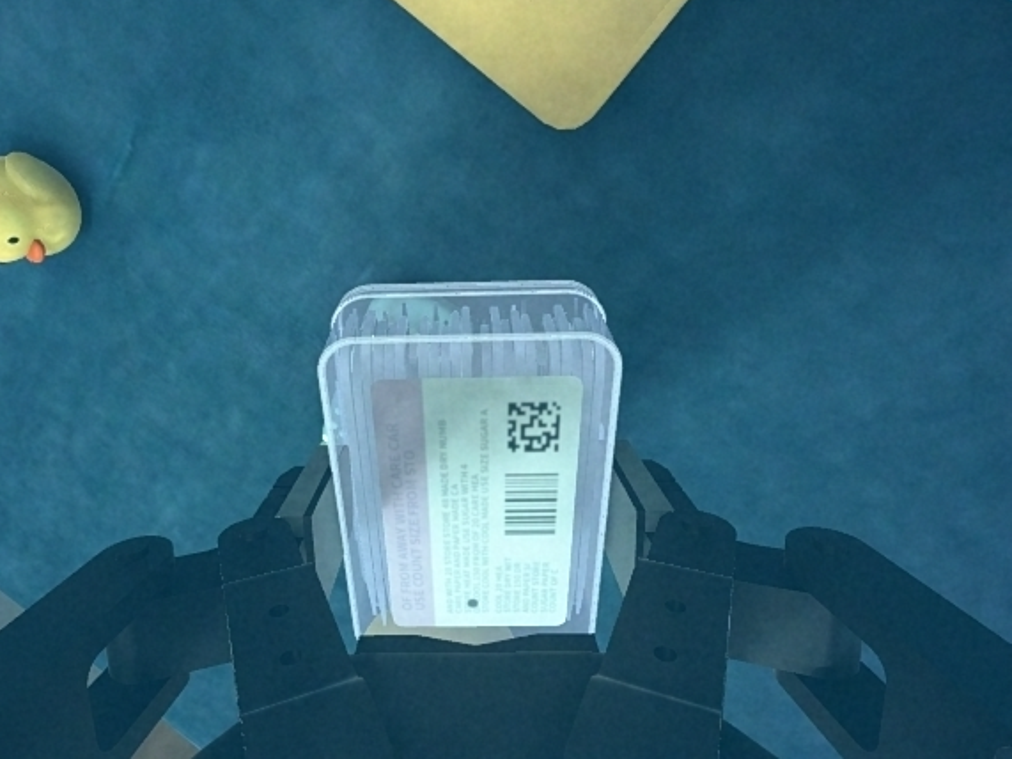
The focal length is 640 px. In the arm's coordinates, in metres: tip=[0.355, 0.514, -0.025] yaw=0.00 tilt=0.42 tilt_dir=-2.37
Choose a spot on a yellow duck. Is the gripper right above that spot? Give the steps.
Yellow duck: at (2, 213)
Going straight down, the gripper lands at: (478, 469)
Offset right in the picture ≈ -0.164 m
Offset up in the picture ≈ 0.043 m
Picture right, in the arm's axes = (cos(yaw), sin(yaw)) = (cos(0.00), sin(0.00)) = (1.000, 0.000)
Picture up, in the arm's axes = (-sin(yaw), cos(yaw)) = (0.000, 1.000)
Move = offset right × picture right + offset up × picture up = -0.164 × (1.000, 0.000) + 0.043 × (0.000, 1.000) = (-0.164, 0.043) m
Goal = tip + move = (0.355, 0.514) + (-0.164, 0.043) = (0.191, 0.557) m
Distance to move = √((-0.164)² + 0.043²) = 0.170 m
Lined up (within 0.02 m)? 0.170 ≥ 0.02, so no
